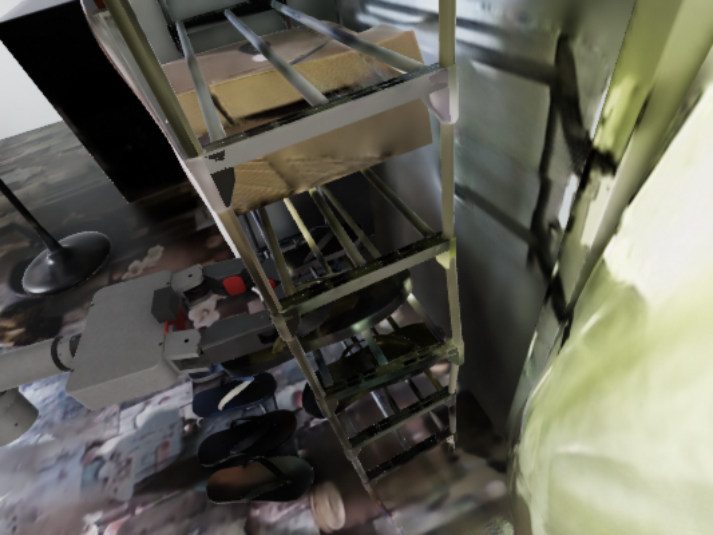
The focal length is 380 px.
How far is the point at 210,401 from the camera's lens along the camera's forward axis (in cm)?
101.9

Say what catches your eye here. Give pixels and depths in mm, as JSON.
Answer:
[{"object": "dark navy flip flop", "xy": [230, 396], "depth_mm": 973}, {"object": "shoe rack", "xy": [356, 104], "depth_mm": 273}]

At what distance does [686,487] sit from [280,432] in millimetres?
807

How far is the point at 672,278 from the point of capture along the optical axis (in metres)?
0.30

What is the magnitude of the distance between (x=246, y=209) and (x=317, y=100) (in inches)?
9.65

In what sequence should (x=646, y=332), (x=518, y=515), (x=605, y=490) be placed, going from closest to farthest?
(x=646, y=332)
(x=605, y=490)
(x=518, y=515)

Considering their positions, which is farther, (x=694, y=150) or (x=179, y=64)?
(x=179, y=64)

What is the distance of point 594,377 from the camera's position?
39.1cm

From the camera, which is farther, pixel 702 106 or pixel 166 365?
pixel 166 365

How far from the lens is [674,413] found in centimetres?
30.3

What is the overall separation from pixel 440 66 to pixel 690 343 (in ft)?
0.91

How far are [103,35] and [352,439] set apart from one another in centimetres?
80.3

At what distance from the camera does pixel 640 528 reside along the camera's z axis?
0.36m

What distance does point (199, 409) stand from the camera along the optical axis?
1005 millimetres

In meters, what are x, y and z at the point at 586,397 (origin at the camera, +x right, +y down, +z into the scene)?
(0.242, 0.137, 0.403)

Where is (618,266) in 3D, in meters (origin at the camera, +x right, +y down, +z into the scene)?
(0.246, -0.001, 0.360)

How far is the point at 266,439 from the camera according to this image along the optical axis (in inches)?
36.70

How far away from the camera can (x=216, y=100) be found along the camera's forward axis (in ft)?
1.33
